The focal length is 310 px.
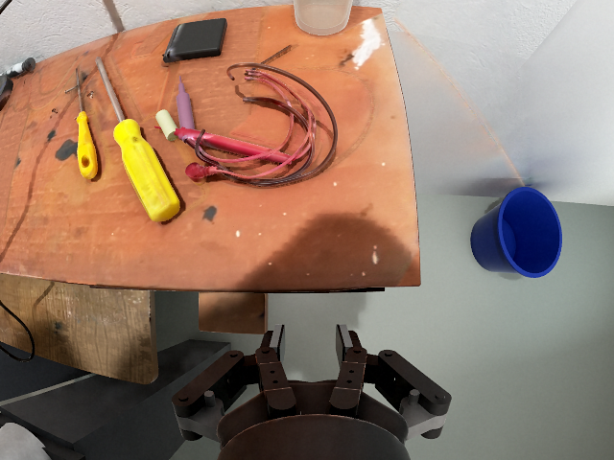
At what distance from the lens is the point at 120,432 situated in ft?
0.914

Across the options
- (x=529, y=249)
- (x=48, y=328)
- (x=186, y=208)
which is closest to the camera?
(x=186, y=208)

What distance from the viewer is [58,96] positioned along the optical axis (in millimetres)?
262

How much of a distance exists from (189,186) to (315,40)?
7.45 inches

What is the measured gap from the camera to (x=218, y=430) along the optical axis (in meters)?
0.107

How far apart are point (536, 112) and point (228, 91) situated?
559mm

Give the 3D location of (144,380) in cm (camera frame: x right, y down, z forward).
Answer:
(-22.3, 20.7, 34.3)

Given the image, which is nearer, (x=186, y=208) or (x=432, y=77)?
(x=186, y=208)

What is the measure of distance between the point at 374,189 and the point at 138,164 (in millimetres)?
188

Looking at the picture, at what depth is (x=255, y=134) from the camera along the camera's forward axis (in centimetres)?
24.6

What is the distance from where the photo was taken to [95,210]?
0.234 meters

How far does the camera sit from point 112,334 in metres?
0.350

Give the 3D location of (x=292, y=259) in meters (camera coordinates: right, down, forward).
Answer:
(-0.011, 0.022, 0.227)

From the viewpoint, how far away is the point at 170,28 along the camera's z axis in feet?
0.905

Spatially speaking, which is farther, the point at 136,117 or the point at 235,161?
the point at 136,117

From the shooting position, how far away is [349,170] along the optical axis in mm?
240

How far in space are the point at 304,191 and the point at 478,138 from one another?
539 mm
